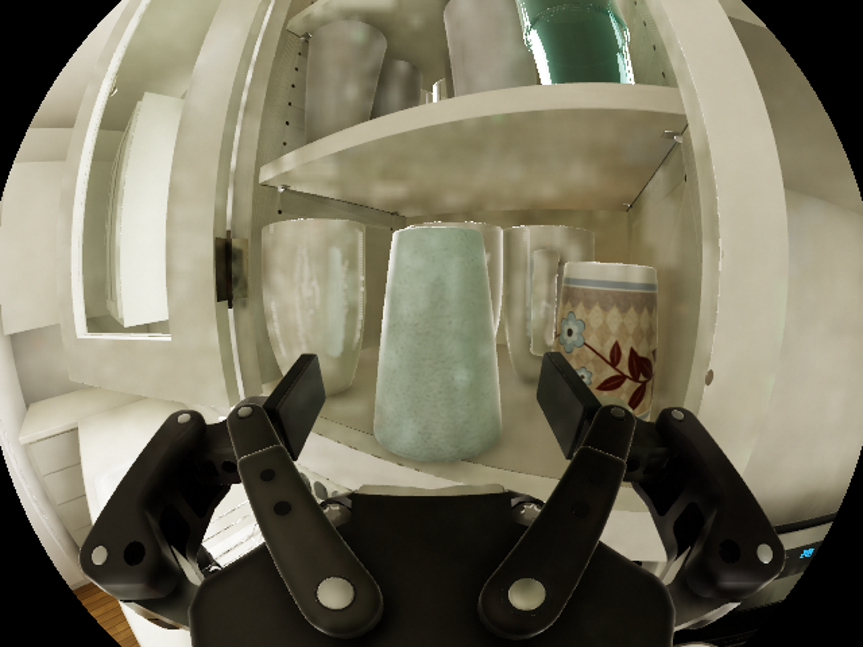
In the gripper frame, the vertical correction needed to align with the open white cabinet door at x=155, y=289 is 2 centimetres up.
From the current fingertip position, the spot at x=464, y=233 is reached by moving 2 centimetres right, 5 centimetres up and 5 centimetres forward.
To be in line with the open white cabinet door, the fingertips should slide 25 centimetres left.
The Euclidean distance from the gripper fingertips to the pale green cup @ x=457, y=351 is 4 centimetres.
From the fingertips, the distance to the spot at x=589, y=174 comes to 22 centimetres.
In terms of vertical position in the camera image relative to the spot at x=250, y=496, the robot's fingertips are further up.
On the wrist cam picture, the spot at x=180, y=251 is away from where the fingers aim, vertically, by 5 centimetres up.
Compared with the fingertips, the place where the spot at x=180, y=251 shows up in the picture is higher.
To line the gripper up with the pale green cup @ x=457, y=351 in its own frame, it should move 1 centimetre right and 1 centimetre down.
